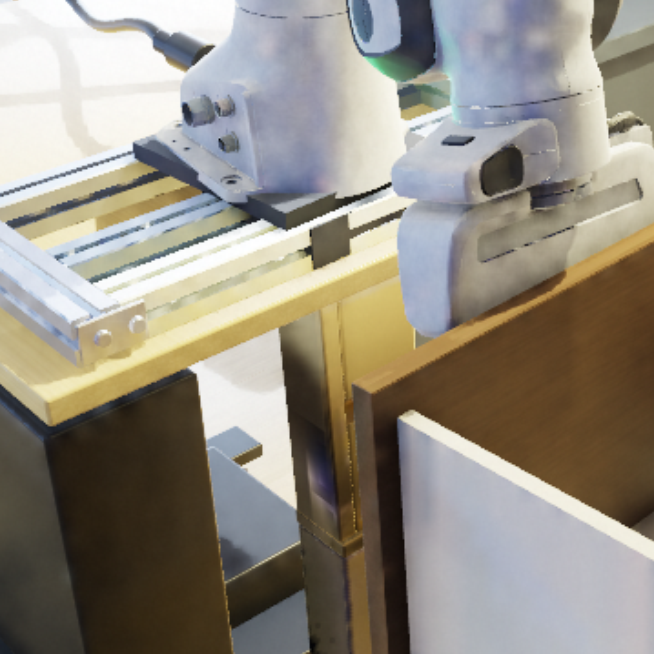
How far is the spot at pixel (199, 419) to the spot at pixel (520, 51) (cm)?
Approximately 79 cm
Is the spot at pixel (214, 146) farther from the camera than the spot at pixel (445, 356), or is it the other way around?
The spot at pixel (214, 146)
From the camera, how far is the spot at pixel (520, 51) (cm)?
Approximately 76 cm
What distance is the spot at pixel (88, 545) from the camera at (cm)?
Approximately 144 cm
